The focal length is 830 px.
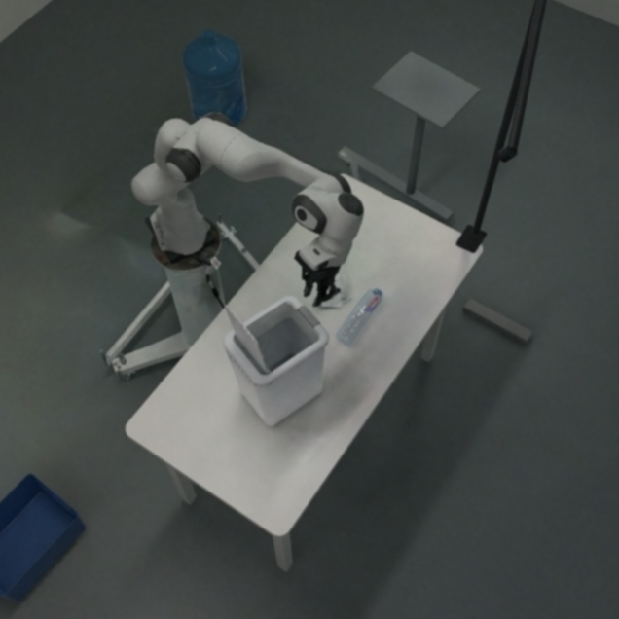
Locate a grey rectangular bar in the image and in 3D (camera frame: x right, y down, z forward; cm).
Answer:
(481, 311), at (72.4, 1.0, 348.8)

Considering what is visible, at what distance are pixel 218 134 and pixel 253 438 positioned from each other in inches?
35.55

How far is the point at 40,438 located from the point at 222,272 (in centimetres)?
103.2

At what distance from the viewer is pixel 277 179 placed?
3915 mm

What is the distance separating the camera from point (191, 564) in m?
3.003

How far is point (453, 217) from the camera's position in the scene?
3791 millimetres

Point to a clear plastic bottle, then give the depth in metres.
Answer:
(351, 325), 2.588 metres

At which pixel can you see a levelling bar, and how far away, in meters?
[229,235], 3.617 meters

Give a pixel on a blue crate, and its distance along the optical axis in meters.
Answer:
[35,526], 3.078 meters

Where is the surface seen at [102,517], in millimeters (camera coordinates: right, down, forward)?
(-774, 778, 3095)

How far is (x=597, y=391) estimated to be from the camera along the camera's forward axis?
333.9cm

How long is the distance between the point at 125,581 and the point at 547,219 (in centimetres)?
237.7

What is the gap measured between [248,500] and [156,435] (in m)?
0.346

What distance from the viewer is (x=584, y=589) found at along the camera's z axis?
9.667 ft

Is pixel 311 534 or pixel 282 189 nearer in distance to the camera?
pixel 311 534

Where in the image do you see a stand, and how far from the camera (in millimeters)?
[424,85], 3228 millimeters

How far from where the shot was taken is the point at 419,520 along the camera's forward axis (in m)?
3.079

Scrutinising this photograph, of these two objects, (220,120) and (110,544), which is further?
(110,544)

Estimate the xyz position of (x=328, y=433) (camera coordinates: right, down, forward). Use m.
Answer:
(0.056, 0.369, 2.457)

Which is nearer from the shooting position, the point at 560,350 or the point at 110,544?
the point at 110,544

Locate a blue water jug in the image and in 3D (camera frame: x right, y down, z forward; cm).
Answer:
[210,84], at (-45.5, -103.9, 381.0)

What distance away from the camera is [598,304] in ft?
11.643

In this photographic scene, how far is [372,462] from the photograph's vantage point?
3194mm
